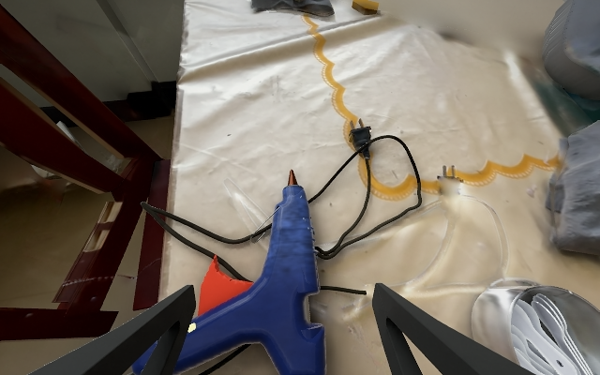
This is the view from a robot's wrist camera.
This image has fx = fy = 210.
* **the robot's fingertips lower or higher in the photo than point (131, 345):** higher
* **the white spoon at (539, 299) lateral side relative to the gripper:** right
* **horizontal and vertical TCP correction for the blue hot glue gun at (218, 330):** left: 5.4 centimeters and down: 7.4 centimeters
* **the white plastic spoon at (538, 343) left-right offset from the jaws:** right: 22.0 centimeters
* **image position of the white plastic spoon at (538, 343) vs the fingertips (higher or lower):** lower
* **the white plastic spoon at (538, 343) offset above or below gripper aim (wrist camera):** down: 10.6 centimeters
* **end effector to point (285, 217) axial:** 10.5 centimeters
